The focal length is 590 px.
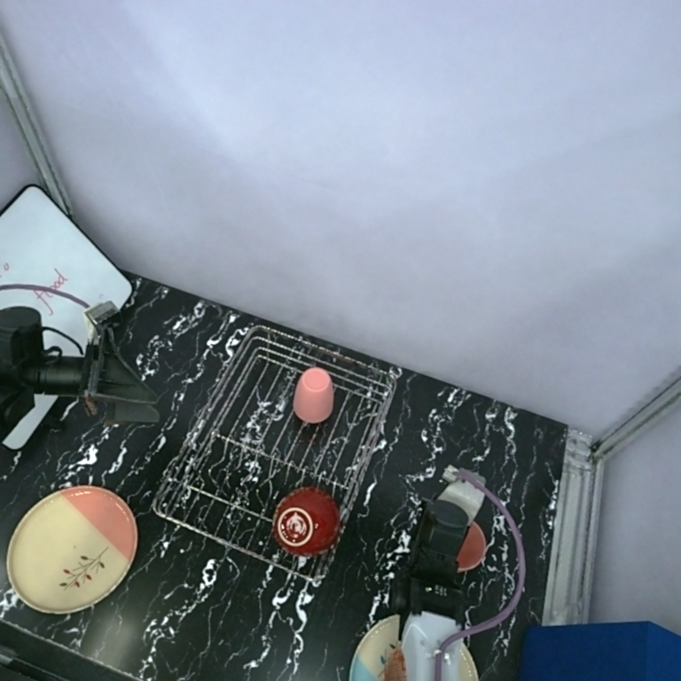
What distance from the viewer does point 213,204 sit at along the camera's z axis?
3.505 ft

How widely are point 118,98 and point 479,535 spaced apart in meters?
0.92

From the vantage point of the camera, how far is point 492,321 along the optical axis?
3.562 feet

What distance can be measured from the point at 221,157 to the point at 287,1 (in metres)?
0.30

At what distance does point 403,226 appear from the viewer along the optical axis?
3.157ft

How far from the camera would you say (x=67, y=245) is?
1155 mm

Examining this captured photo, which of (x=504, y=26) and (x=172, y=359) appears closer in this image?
(x=504, y=26)

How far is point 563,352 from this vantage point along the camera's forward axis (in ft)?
3.59

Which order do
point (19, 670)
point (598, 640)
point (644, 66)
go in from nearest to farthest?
point (644, 66)
point (598, 640)
point (19, 670)

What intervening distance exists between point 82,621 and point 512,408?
35.17 inches

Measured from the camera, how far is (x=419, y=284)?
1066mm

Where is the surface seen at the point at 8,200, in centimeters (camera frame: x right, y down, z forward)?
(-60.3, -25.4, 106.5)

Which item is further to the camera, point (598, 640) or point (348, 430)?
point (348, 430)

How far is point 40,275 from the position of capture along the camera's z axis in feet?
3.63

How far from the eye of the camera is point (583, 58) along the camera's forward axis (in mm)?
662

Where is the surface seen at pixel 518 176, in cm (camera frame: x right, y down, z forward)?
(24.7, -22.8, 81.6)

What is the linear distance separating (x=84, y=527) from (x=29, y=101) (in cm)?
74.1
